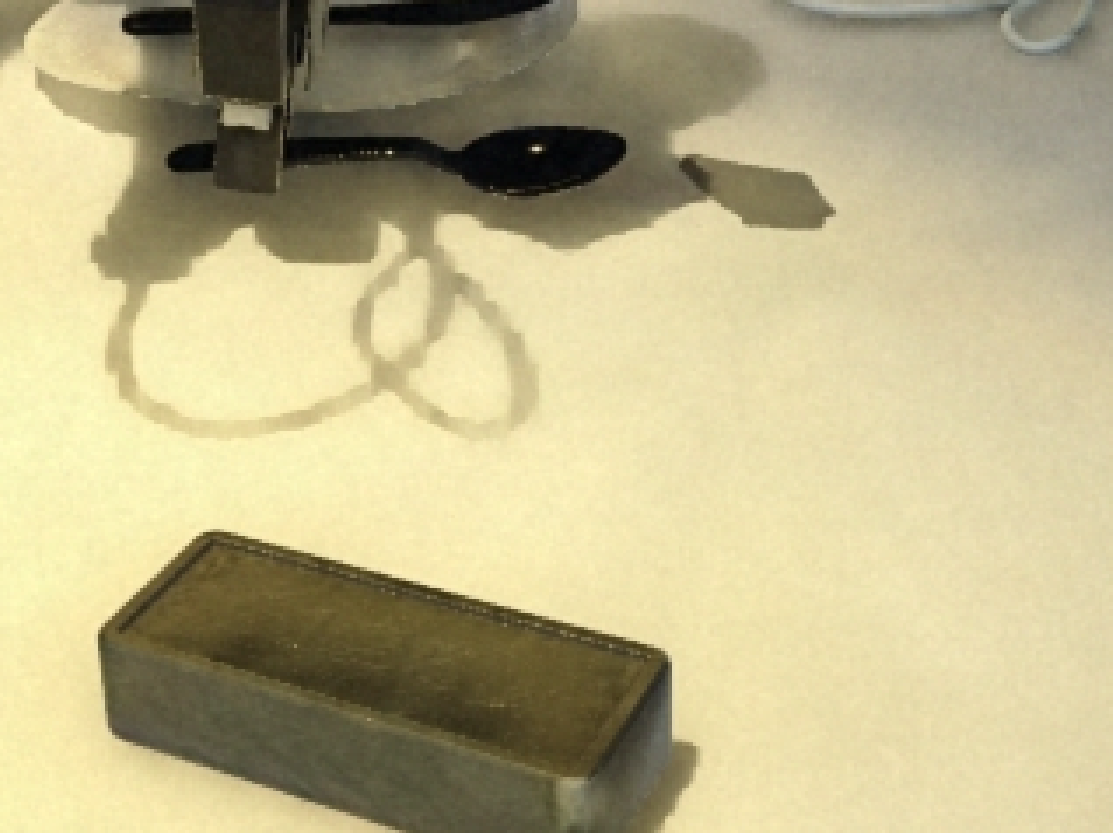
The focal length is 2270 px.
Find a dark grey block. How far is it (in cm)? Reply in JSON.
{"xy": [208, 652], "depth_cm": 51.7}
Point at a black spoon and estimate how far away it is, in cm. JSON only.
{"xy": [575, 159], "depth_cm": 77.6}
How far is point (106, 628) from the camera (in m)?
0.525
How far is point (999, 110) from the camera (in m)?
0.842
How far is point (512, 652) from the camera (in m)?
0.512
